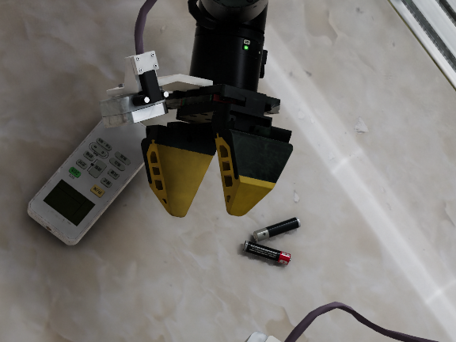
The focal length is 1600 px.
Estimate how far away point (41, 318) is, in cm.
135.3
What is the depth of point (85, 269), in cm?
137.6
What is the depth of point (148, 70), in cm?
123.0
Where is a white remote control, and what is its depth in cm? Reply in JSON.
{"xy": [94, 176], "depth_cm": 139.1}
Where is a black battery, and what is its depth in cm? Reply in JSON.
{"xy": [267, 253], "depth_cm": 139.8}
